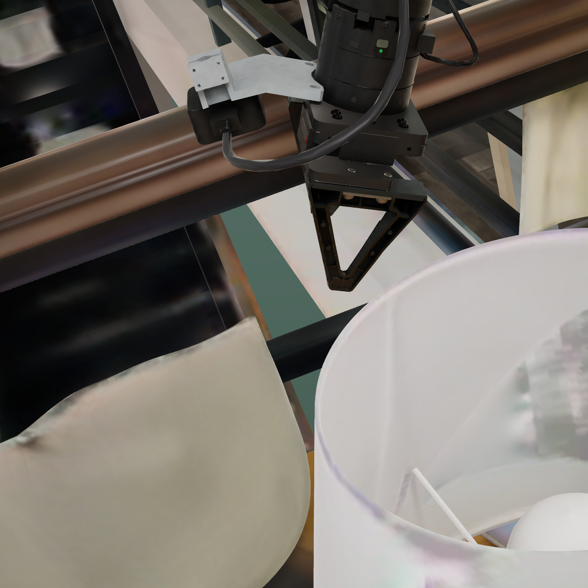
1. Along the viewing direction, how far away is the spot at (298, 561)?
Around 78.9 centimeters.
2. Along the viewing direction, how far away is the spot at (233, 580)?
Around 70.9 centimeters.
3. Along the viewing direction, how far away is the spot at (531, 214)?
Around 106.6 centimeters.
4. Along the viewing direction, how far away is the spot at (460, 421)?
Around 43.9 centimeters.
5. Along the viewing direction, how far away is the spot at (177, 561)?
Around 68.5 centimeters.
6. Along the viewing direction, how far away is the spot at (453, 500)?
Around 47.3 centimeters.
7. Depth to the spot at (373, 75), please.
62.1 centimeters from the camera.
